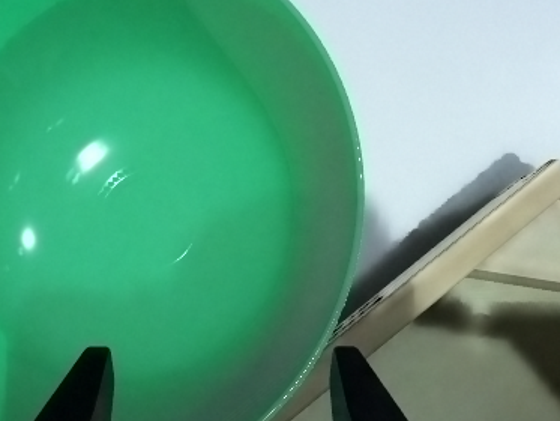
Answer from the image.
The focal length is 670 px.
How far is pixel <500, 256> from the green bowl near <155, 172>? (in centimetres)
12.6 cm
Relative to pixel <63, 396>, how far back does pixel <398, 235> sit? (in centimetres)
14.0 cm
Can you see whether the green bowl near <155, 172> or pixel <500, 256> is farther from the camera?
the green bowl near <155, 172>
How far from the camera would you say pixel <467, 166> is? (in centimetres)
24.9 cm
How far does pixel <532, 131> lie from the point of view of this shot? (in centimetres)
24.9 cm
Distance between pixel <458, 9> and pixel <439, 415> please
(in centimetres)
14.5 cm
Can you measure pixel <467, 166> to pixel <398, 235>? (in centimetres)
3.5 cm
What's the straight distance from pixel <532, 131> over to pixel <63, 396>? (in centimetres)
19.7 cm
